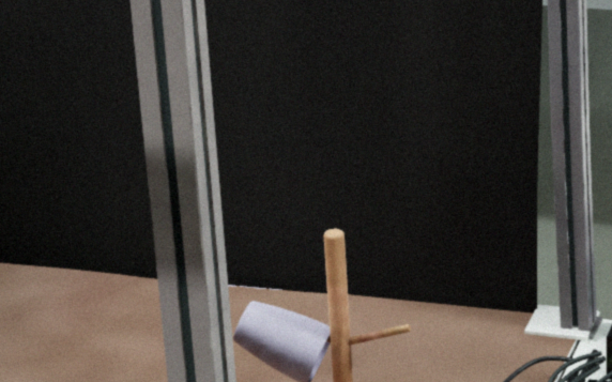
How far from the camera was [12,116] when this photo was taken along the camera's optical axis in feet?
10.109

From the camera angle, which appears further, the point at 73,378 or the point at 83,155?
the point at 83,155

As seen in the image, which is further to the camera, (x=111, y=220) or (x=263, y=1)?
(x=111, y=220)

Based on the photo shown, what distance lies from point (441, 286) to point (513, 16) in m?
0.415

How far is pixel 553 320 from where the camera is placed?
9.596ft

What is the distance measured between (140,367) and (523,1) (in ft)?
2.257

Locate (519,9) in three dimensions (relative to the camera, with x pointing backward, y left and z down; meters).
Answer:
(-2.770, -0.268, -0.228)

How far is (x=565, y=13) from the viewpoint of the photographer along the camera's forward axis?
2719 millimetres

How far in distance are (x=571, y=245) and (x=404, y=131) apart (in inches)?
10.50

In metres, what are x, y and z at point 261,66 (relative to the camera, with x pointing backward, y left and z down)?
(-2.940, 0.059, -0.165)

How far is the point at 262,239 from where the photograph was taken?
304.2 centimetres

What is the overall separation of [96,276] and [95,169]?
0.160 m

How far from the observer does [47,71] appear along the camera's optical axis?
3034mm

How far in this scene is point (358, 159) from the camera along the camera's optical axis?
2951 millimetres

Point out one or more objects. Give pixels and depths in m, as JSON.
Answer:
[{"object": "lilac cup", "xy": [285, 345], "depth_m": 2.632}]

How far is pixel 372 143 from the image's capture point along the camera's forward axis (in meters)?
2.934

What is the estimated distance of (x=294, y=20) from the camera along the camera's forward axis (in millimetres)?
2892
